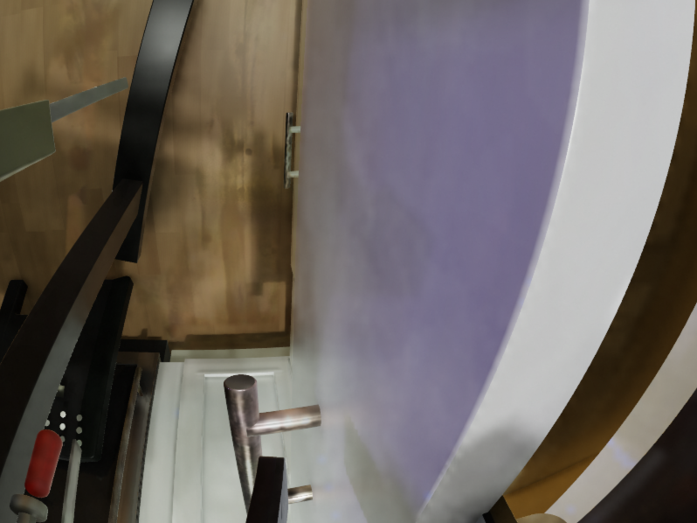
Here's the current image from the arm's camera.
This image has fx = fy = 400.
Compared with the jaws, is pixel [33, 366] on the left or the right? Left, that's it.
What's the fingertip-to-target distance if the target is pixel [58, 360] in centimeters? The fingertips are 43.4cm from pixel [58, 360].
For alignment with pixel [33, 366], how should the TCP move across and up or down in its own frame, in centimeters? Move 30.4cm left and 10.3cm down.
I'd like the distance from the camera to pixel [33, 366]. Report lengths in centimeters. That's 31.1cm.
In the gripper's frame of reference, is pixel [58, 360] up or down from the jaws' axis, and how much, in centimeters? You'd move 12.3cm down.
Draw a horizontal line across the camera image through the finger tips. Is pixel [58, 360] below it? No.
